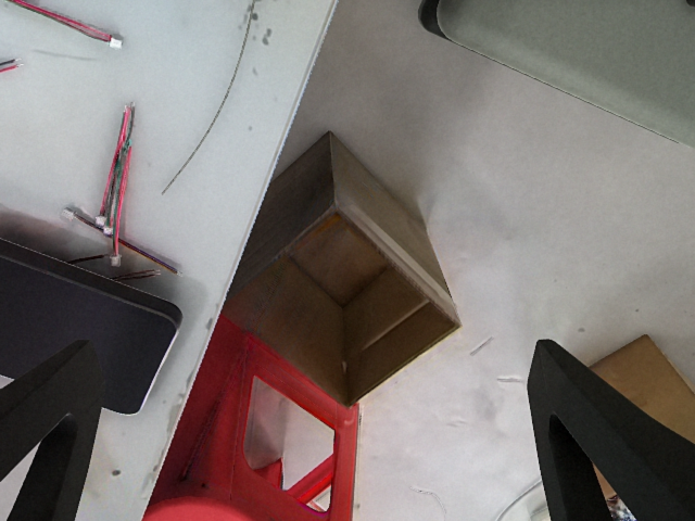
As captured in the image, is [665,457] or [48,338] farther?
[48,338]

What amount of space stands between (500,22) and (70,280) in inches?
27.55

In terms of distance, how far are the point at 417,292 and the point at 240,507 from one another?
43.5cm

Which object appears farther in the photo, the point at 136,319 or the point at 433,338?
the point at 433,338

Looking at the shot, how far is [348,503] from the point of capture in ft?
3.332

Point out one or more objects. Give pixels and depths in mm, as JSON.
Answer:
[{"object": "cardboard box", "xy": [343, 258], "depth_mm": 1183}]

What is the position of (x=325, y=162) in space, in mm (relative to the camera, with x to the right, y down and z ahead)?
(-34, -148, 963)

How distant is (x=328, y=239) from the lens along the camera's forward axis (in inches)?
45.75

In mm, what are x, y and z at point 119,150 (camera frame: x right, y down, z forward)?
(-99, -48, 279)

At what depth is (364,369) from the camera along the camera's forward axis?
1024mm

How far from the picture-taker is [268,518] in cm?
86.4

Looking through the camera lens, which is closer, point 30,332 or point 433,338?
point 30,332

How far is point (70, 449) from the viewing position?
11.9 centimetres

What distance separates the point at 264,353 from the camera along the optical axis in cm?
110.1

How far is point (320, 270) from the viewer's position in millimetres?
1192

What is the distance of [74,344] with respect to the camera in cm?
12.4

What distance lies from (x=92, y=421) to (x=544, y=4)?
0.830 m

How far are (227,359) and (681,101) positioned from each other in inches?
30.31
